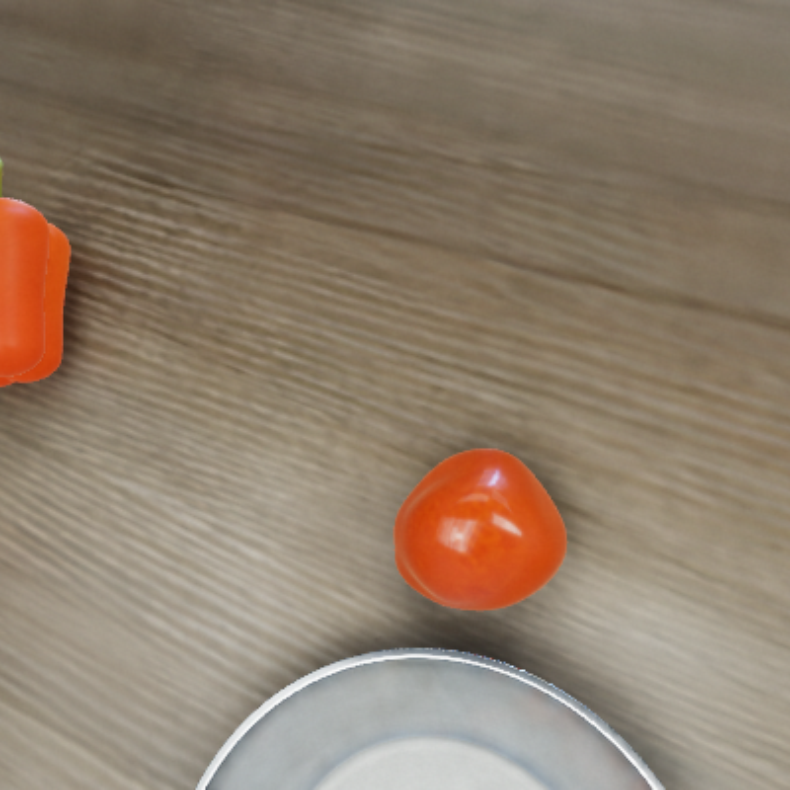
Prompt: For a two-finger grasp, how wide is the red tomato at pixel x=447, y=542 (mm)?
Response: 44

